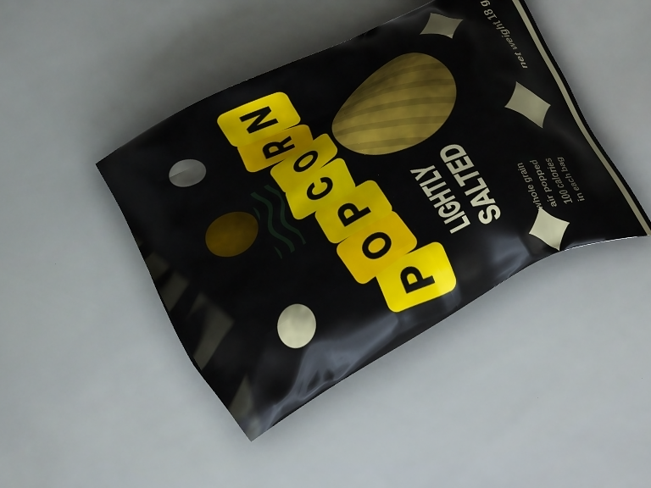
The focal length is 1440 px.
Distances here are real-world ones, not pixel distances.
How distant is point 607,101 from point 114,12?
0.19 m

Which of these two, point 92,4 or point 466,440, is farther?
point 92,4

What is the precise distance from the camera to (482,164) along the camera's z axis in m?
0.49

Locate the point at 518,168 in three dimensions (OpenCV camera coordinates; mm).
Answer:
(66, -26, 490)

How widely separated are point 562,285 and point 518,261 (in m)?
0.04

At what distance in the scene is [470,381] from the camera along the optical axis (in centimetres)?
50.8

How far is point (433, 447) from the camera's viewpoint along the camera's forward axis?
50.3 cm

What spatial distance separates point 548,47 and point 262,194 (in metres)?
0.13

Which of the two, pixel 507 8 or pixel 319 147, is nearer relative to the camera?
pixel 319 147

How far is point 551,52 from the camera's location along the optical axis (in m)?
0.54

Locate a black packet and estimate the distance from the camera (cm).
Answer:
[469, 169], 48.6 cm

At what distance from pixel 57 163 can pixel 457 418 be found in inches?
7.01

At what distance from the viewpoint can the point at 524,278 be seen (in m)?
0.52

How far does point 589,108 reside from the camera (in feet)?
1.75

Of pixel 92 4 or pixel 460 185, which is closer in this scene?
pixel 460 185

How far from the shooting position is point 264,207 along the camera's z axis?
1.613 ft

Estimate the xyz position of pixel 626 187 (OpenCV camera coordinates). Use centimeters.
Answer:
(10.6, -2.0, 50.5)

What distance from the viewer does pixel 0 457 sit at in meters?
0.52
